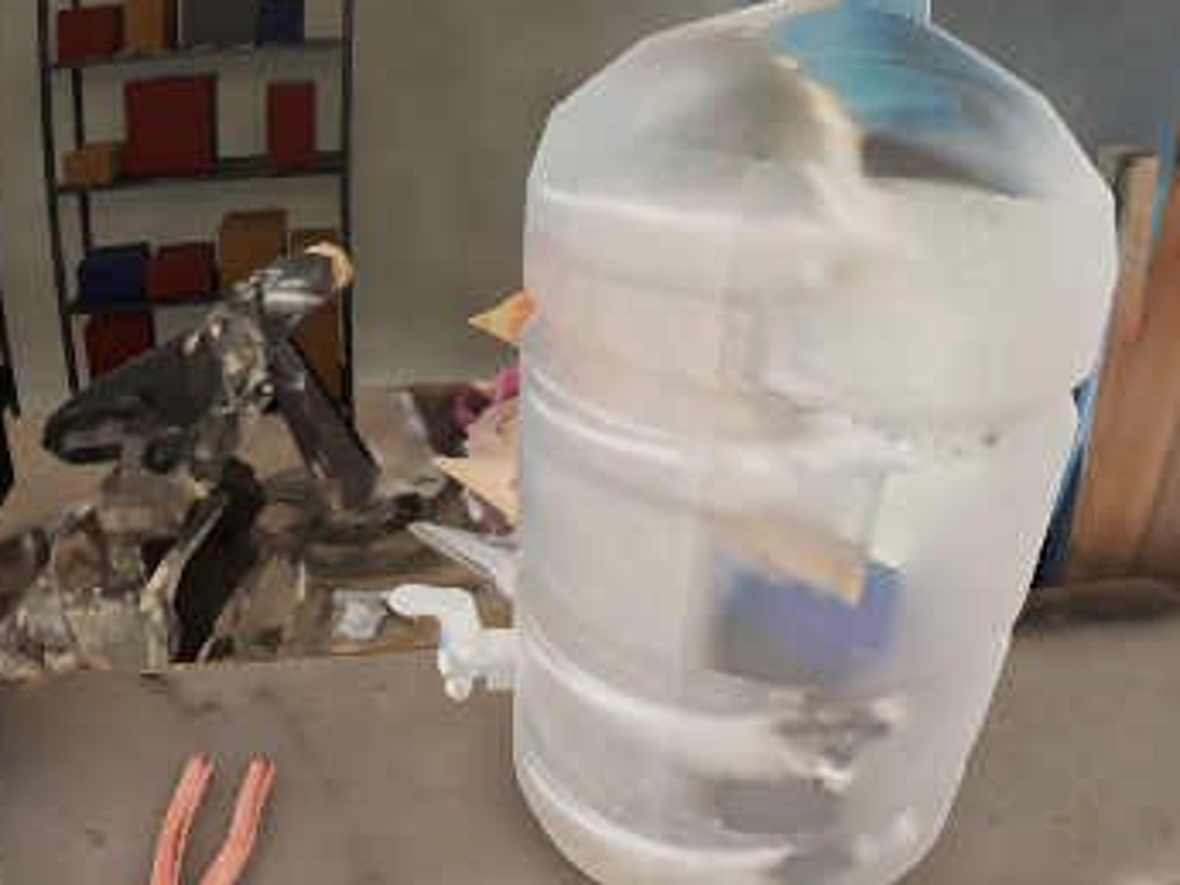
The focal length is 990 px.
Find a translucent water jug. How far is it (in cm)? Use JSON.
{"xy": [867, 374], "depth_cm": 33.6}
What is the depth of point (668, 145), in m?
0.33
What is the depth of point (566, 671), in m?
0.46
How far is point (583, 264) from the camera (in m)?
0.36
